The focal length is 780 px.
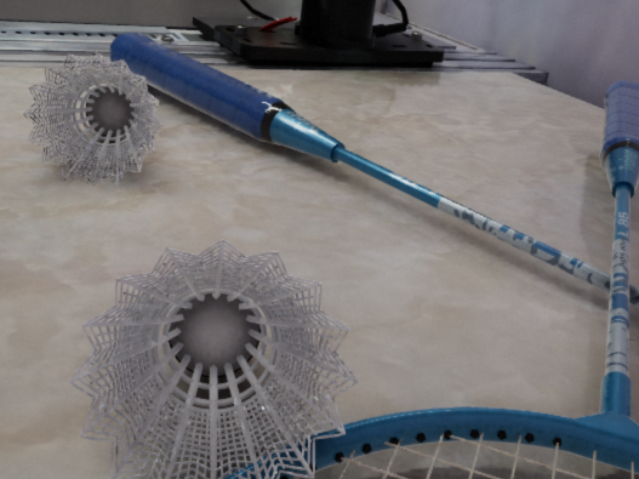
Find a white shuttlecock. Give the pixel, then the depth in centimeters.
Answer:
(109, 103), 41.1 centimeters

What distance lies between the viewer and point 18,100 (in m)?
0.460

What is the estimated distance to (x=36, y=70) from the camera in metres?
0.522

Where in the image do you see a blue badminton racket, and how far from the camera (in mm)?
(262, 125), 431 mm

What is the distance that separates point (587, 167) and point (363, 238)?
0.692ft

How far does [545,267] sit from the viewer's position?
34.2cm

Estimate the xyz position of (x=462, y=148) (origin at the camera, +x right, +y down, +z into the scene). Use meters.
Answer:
(0.090, -0.057, 0.490)

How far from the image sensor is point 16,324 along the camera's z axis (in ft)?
0.821

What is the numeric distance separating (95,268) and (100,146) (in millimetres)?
125

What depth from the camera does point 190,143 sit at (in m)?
0.430

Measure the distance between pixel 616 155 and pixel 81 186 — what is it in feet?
0.902

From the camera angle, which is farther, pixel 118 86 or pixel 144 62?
pixel 144 62

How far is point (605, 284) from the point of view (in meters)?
0.310

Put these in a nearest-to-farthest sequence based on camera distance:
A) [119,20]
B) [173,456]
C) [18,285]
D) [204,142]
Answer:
[173,456] → [18,285] → [204,142] → [119,20]

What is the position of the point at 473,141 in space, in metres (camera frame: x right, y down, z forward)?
(0.100, -0.064, 0.508)

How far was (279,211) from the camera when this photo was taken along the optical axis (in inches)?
14.19

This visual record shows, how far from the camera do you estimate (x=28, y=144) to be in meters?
0.396

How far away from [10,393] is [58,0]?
1.983 feet

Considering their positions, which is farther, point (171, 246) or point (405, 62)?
point (405, 62)
